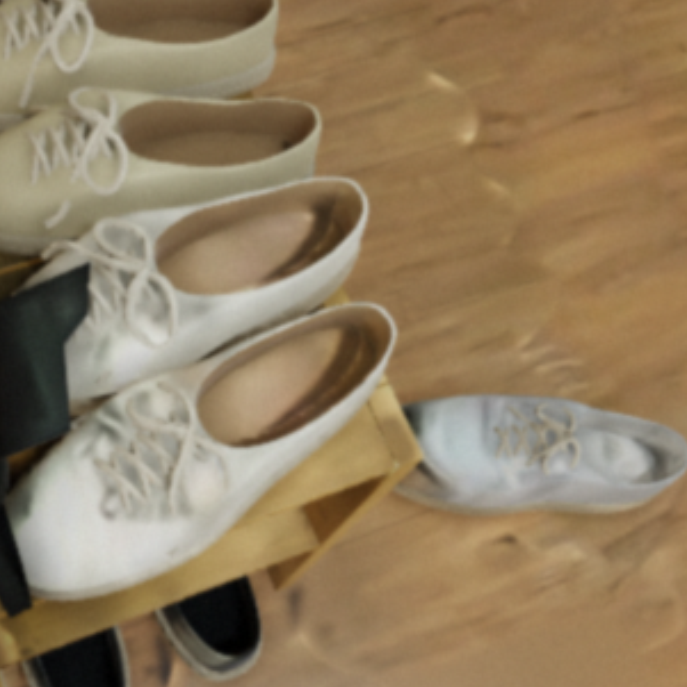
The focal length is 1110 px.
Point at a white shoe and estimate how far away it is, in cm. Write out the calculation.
Pixel: (135, 516)
Endpoints: (16, 545), (387, 359)
Size in pixels = sqrt((387 - 16)^2 + (545 - 359)^2) = 415 px
Actual size ≈ 21.2 cm
Distance from the camera = focal length * actual size / size in pixels = 1110 * 21.2 / 415 = 56.7 cm
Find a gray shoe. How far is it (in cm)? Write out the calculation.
Pixel: (546, 462)
Endpoints: (539, 397), (539, 508)
Size in pixels = 508 - 397 = 111 px
Actual size ≈ 10.7 cm
Distance from the camera = focal length * actual size / size in pixels = 1110 * 10.7 / 111 = 107.0 cm
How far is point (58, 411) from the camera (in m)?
0.54
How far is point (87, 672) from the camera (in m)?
0.93
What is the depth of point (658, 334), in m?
1.16
